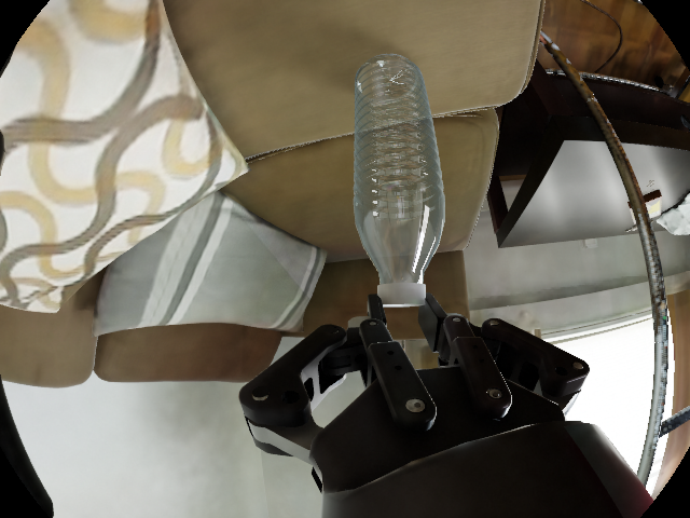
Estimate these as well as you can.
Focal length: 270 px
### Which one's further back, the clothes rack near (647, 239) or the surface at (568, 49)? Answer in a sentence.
Of the clothes rack near (647, 239) and the surface at (568, 49), the one sitting further away is the surface at (568, 49).

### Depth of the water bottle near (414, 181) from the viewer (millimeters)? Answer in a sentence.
The camera is separated from the water bottle near (414, 181) by 144 millimeters.

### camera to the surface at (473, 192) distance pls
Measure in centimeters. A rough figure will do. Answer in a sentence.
From the viewpoint of this photo, the surface at (473, 192) is 46 centimeters away.

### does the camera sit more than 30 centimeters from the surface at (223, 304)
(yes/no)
Yes.

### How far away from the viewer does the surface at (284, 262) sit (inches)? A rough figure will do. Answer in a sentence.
The distance from the camera to the surface at (284, 262) is 26 inches.

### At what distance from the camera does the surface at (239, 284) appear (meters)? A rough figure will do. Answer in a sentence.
The camera sees the surface at (239, 284) at a depth of 0.58 meters.

